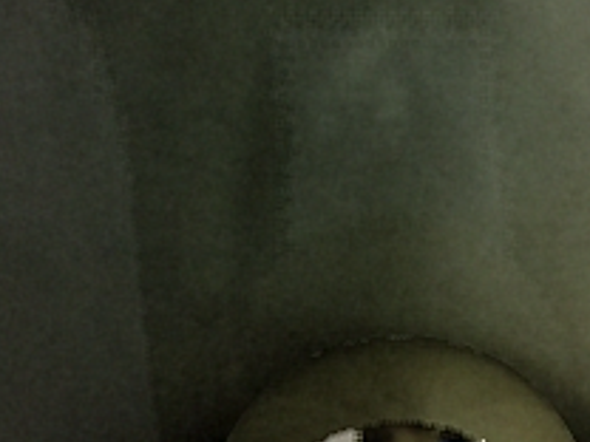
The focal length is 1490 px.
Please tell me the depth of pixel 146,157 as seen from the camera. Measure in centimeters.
Approximately 8.3 centimeters.
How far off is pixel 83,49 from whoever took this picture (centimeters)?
Maybe 7.9 centimeters.
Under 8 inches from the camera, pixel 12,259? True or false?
true
